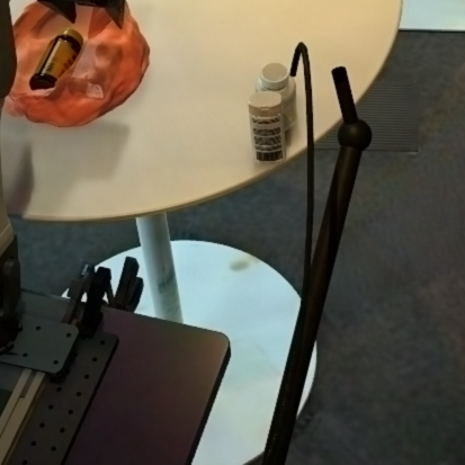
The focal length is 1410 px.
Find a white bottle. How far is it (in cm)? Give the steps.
Pixel: (274, 152)
Edge pixels: (251, 139), (284, 137)
Span in pixels = sqrt((284 - 251)^2 + (139 - 137)^2) = 33 px
True span ≈ 4.6 cm
Distance from the camera = focal length * true span / span in pixels = 1410 * 4.6 / 33 = 196.5 cm
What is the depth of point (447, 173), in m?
3.297
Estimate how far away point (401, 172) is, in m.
3.298
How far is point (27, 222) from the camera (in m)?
3.195
